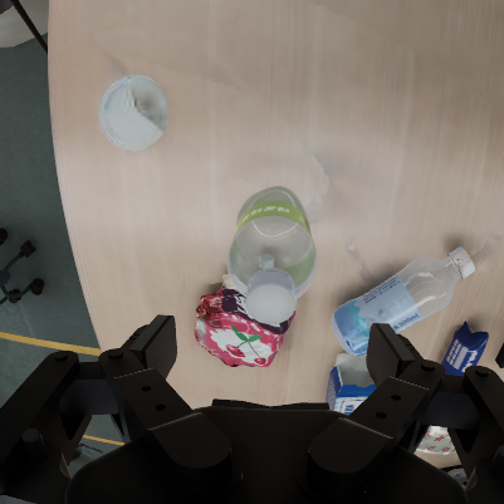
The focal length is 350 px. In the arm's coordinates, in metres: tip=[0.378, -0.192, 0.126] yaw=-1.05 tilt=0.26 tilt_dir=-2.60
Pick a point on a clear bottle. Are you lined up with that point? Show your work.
Clear bottle: at (289, 248)
Spot straight below the gripper: (274, 259)
Error right in the picture ≈ 0.010 m
Error up in the picture ≈ 0.005 m
Picture right, in the arm's axes = (cos(yaw), sin(yaw)) = (cos(-1.05), sin(-1.05)) = (0.498, -0.867)
Picture up, in the arm's axes = (-sin(yaw), cos(yaw)) = (0.867, 0.498)
Move = error right * picture right + error up * picture up = 0.010 * (0.498, -0.867) + 0.005 * (0.867, 0.498) = (0.009, -0.006) m
Target = tip + move = (0.378, -0.192) + (0.009, -0.006) = (0.387, -0.198) m
Length of the move = sqrt(0.009^2 + (-0.006)^2) = 0.011 m
Lined up (within 0.02 m)? 0.011 < 0.02, so yes
